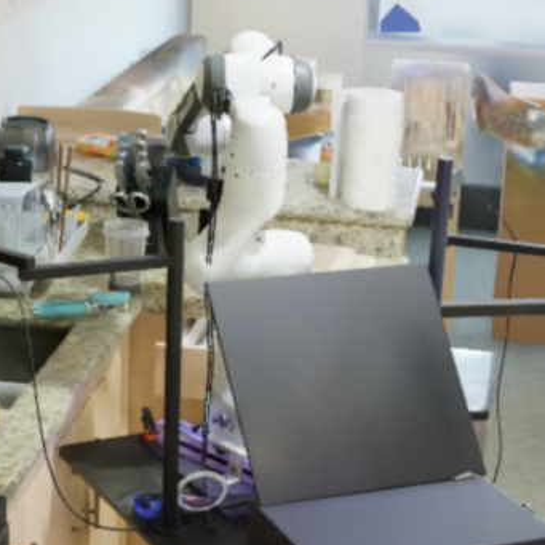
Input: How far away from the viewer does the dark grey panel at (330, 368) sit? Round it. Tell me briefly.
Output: The dark grey panel at (330, 368) sits about 3.0 m away.
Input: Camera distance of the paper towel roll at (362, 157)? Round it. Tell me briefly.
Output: Maybe 4.2 m.
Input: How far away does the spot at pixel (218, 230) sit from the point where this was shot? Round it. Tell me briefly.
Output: The camera is 3.1 m from the spot at pixel (218, 230).
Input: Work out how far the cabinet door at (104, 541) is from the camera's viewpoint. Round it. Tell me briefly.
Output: It's 3.8 m away.
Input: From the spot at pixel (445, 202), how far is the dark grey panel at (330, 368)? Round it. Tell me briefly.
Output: Just about 0.4 m.
